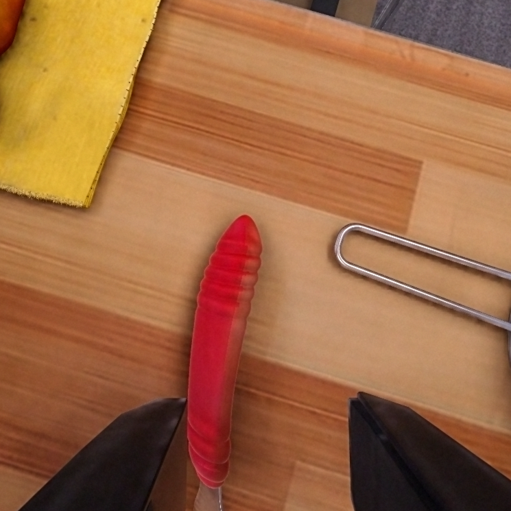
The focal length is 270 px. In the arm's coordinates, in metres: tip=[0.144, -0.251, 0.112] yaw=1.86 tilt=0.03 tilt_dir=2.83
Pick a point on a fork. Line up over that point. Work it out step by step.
Fork: at (210, 409)
Going straight down, the gripper lands at: (253, 358)
Gap right in the image ≈ -0.013 m
Gap up in the image ≈ -0.005 m
Image right, in the arm's axes = (cos(yaw), sin(yaw)) = (cos(1.86), sin(1.86)) = (-0.285, 0.958)
Image up, in the arm's axes = (-sin(yaw), cos(yaw)) = (-0.958, -0.285)
Move = gap right * image right + gap up * image up = -0.013 * (-0.285, 0.958) + (-0.005) * (-0.958, -0.285) = (0.008, -0.011) m
Target = tip + move = (0.144, -0.251) + (0.008, -0.011) = (0.152, -0.262) m
Length of the move = sqrt(0.008^2 + (-0.011)^2) = 0.014 m
Lined up before the move (within 0.02 m)? 0.014 < 0.02, so yes
